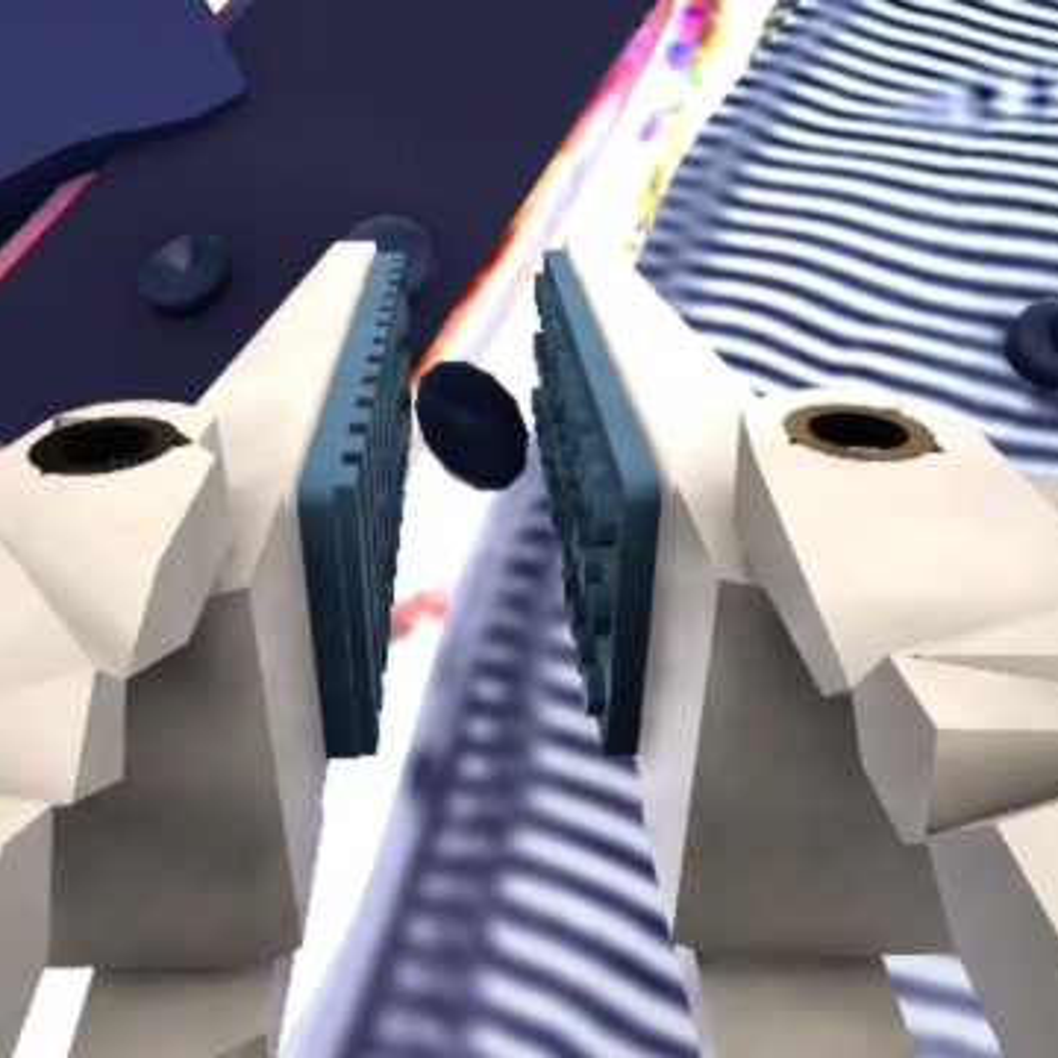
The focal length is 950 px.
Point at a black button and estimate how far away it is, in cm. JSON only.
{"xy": [480, 427], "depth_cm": 10.3}
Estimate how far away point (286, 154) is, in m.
0.155
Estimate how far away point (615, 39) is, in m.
0.165
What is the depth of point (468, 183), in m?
0.153
